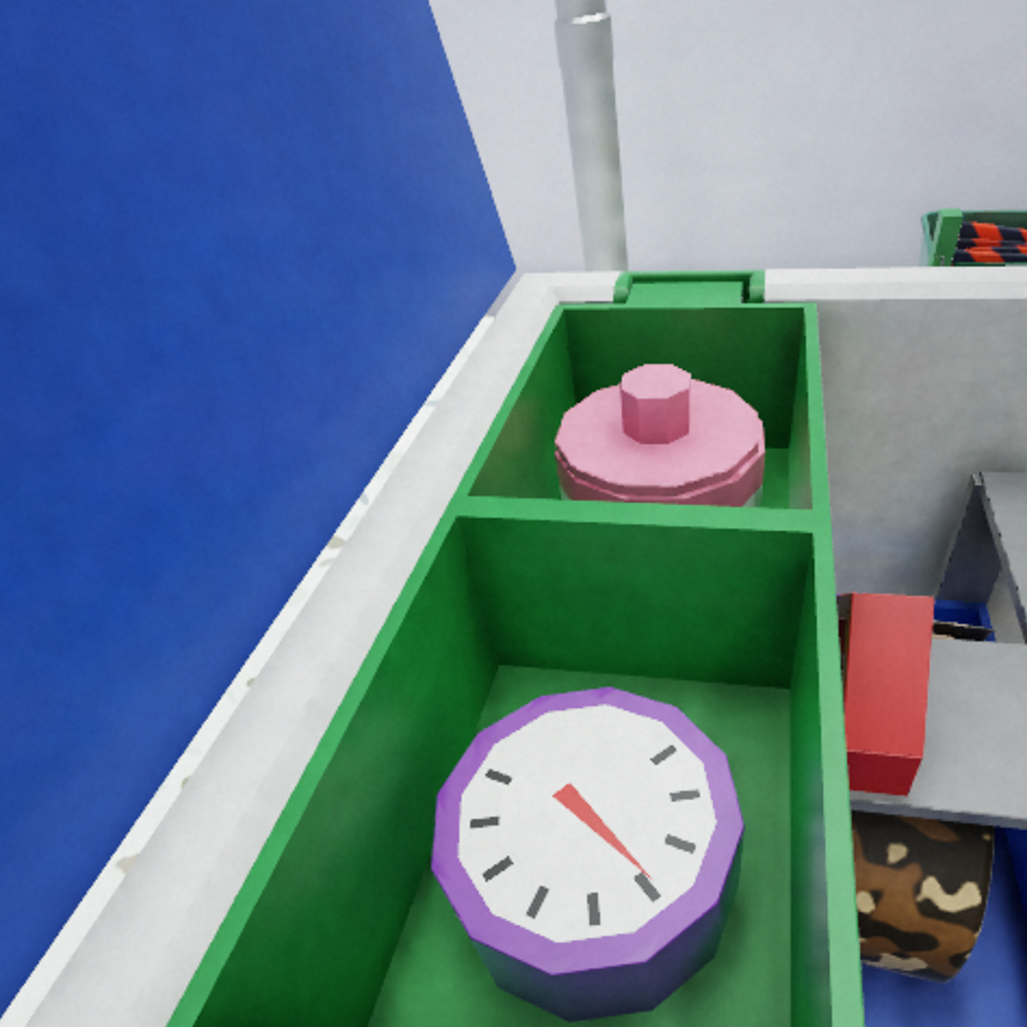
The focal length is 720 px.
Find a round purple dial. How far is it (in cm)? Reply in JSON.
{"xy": [590, 865], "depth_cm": 10.3}
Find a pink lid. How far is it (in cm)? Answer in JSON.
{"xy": [622, 451], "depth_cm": 16.0}
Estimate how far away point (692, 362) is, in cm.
19.5
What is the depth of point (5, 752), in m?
0.07
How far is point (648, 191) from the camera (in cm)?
65.2
